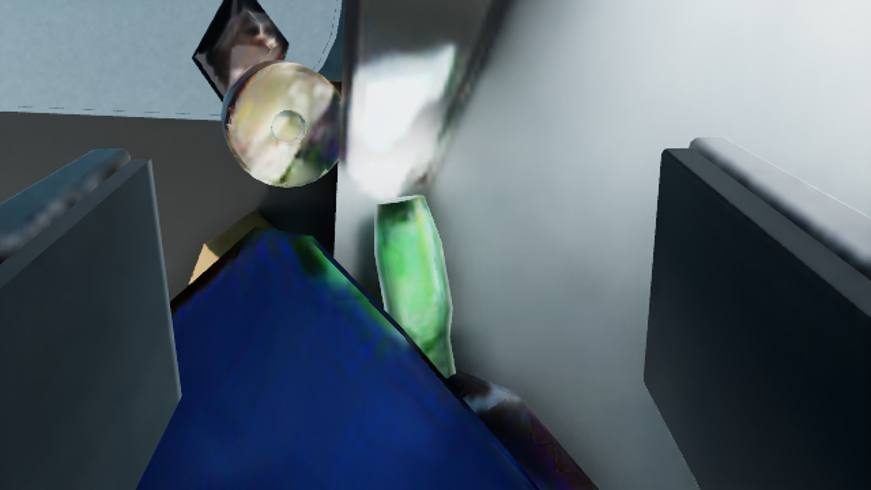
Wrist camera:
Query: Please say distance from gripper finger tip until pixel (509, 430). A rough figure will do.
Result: approximately 2 inches
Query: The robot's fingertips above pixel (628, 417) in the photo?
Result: yes
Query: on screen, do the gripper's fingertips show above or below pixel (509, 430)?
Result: above
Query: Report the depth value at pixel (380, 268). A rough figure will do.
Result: approximately 5 inches
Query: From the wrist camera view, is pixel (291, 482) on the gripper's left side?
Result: yes
